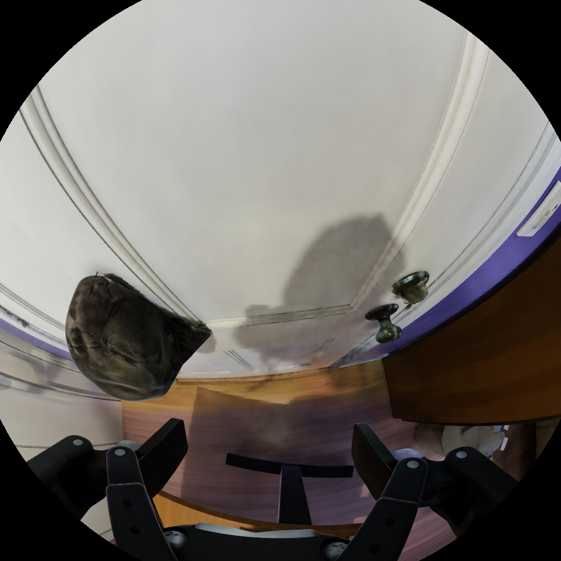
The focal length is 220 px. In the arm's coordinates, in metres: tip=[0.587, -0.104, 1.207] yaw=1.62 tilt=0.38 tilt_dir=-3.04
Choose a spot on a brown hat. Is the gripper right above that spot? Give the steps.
Brown hat: pixel (103, 338)
Where the gripper would land: (283, 397)
Error right in the picture ≈ -0.164 m
Error up in the picture ≈ 0.051 m
Picture right, in the arm's axes = (cos(yaw), sin(yaw)) = (cos(1.62), sin(1.62)) = (-0.049, 0.999)
Picture up, in the arm's axes = (-sin(yaw), cos(yaw)) = (-0.999, -0.049)
Move = error right · picture right + error up · picture up = -0.164 · (-0.049, 0.999) + 0.051 · (-0.999, -0.049) = (-0.043, -0.166) m
New position = tip + move = (0.587, -0.104) + (-0.043, -0.166) = (0.544, -0.270) m
Length of the move = √((-0.043)² + (-0.166)²) = 0.171 m
Lined up (within 0.02 m)? 0.171 ≥ 0.02, so no
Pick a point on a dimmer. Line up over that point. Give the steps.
Dimmer: pixel (519, 234)
Where the gripper would land: (283, 397)
Error right in the picture ≈ 0.384 m
Error up in the picture ≈ 0.176 m
Picture right, in the arm's axes = (cos(yaw), sin(yaw)) = (cos(1.62), sin(1.62)) = (-0.049, 0.999)
Picture up, in the arm's axes = (-sin(yaw), cos(yaw)) = (-0.999, -0.049)
Move = error right · picture right + error up · picture up = 0.384 · (-0.049, 0.999) + 0.176 · (-0.999, -0.049) = (-0.195, 0.375) m
New position = tip + move = (0.587, -0.104) + (-0.195, 0.375) = (0.392, 0.271) m
Length of the move = √((-0.195)² + 0.375²) = 0.423 m
Lined up to begin with (within 0.02 m)? 0.423 ≥ 0.02, so no
